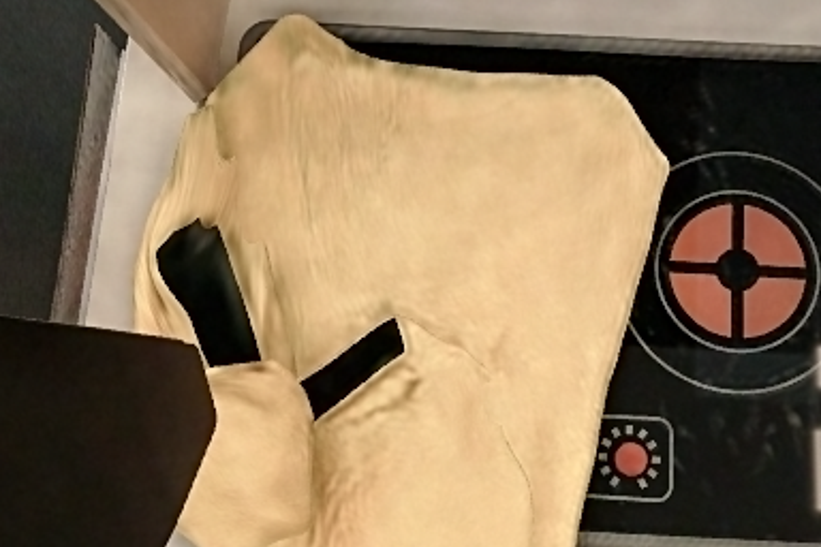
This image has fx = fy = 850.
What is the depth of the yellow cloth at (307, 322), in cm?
30.0
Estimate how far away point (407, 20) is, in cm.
34.2
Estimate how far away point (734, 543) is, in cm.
29.9
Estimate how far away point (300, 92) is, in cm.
32.4
